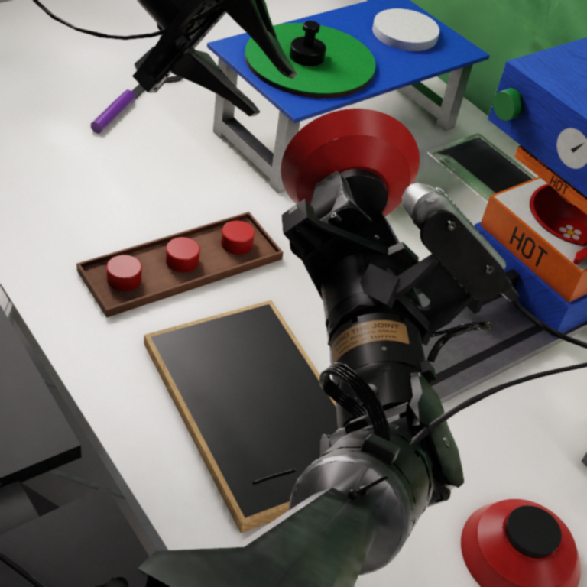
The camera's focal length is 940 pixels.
Question: Tell which is farther away: the red cylinder at pixel 180,253 or the blue table at pixel 436,50. Answer in a sentence.
Answer: The blue table is further away.

Question: Tell which is farther away: the black knobbed cylinder at pixel 308,52 or the spot at 510,548. Answer in a sentence.
Answer: The black knobbed cylinder at pixel 308,52 is further away.

Question: Tell which is farther away: the spot at 372,367 or the spot at 462,1. Answer in a sentence.
Answer: The spot at 462,1 is further away.

Question: Tell which is farther away: the spot at 330,540 or the spot at 21,130. Answer in a sentence.
Answer: The spot at 21,130 is further away.

Question: Tell which is farther away: the spot at 343,556 or the spot at 181,205. Answer in a sentence.
Answer: The spot at 181,205 is further away.

Question: The black knobbed cylinder at pixel 308,52 from the blue table at pixel 436,50, distance? Tell me briefly.
Answer: Close to 184 mm.

Question: How far are the red cylinder at pixel 180,253 and the spot at 330,540 from each other? Answer in a sentence.
Answer: My estimate is 657 mm.

Question: In the actual world, the spot at 343,556 is how far from the spot at 462,1? Answer in a sentence.
Answer: It comes to 1083 mm.

